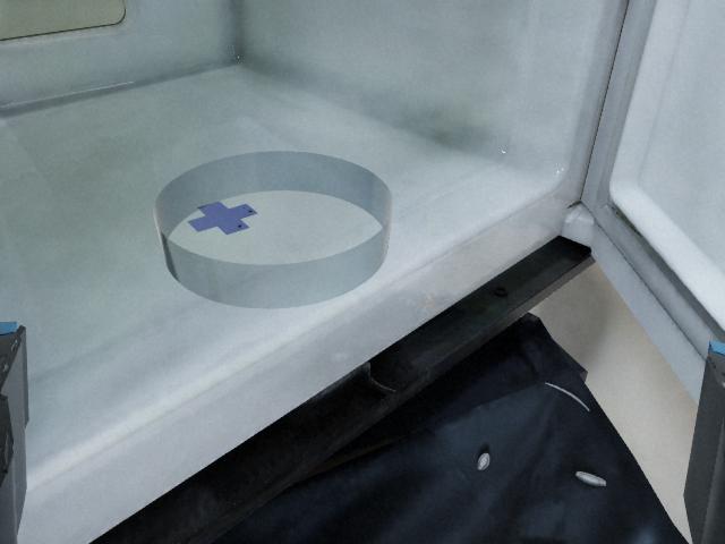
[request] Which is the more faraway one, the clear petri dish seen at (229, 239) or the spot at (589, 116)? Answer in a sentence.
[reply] Given the clear petri dish seen at (229, 239) and the spot at (589, 116), the farther one from the lens is the spot at (589, 116).
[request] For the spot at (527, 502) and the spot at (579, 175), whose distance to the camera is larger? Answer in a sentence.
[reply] Seen from the camera, of the spot at (527, 502) and the spot at (579, 175) the further one is the spot at (579, 175).
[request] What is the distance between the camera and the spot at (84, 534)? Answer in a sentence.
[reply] The spot at (84, 534) appears at a camera distance of 17.7 centimetres.
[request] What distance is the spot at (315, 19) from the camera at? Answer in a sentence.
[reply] The spot at (315, 19) lies at roughly 38.4 centimetres from the camera.
